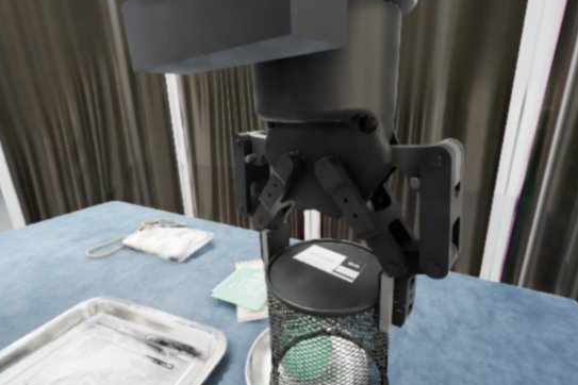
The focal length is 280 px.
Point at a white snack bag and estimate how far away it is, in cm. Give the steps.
Location: (153, 239)
Opposite edges: (164, 258), (170, 227)
Size in pixels = sqrt((170 - 164)^2 + (258 - 227)^2) = 32 px
Actual size: about 6.9 cm
Depth = focal length * actual size / size in pixels = 280 * 6.9 / 32 = 60.4 cm
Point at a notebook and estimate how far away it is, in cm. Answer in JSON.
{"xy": [263, 313], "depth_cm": 40.4}
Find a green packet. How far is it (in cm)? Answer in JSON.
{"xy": [252, 285], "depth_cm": 44.7}
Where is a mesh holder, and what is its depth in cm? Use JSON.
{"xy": [310, 274], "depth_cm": 18.2}
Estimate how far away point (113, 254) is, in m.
0.590
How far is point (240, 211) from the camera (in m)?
0.207
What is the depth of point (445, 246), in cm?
12.0
